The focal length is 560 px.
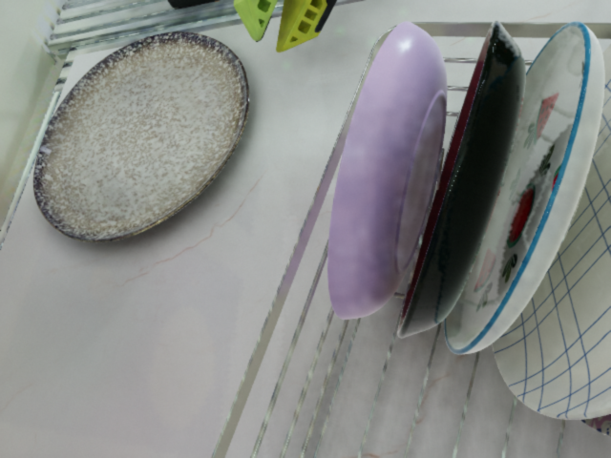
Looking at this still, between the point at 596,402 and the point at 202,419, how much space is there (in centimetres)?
31.6

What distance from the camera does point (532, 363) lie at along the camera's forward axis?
13.11 inches

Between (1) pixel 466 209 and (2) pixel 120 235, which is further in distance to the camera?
(2) pixel 120 235

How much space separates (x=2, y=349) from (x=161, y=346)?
0.625 feet

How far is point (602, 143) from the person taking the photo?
35.5cm

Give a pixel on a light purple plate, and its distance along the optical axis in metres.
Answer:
(377, 246), 0.312 metres

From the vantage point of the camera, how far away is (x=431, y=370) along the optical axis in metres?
0.427

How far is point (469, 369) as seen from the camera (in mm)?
419

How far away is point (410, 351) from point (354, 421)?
68 millimetres

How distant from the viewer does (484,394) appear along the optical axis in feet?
1.337

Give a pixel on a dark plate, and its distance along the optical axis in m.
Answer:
(470, 189), 0.270 m

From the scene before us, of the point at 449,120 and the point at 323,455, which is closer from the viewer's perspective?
the point at 323,455

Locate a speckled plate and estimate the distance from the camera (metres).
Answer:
(163, 117), 0.642 metres

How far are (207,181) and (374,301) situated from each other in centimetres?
26.0

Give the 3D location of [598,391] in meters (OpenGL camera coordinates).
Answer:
(0.137, -0.076, -0.263)

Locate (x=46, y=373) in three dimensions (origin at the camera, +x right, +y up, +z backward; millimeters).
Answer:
(-251, -140, -546)

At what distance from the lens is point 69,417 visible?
515mm

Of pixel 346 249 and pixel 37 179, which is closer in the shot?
pixel 346 249

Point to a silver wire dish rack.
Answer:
(305, 232)

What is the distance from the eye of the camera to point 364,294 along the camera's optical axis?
33.3 cm

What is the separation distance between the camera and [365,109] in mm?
292
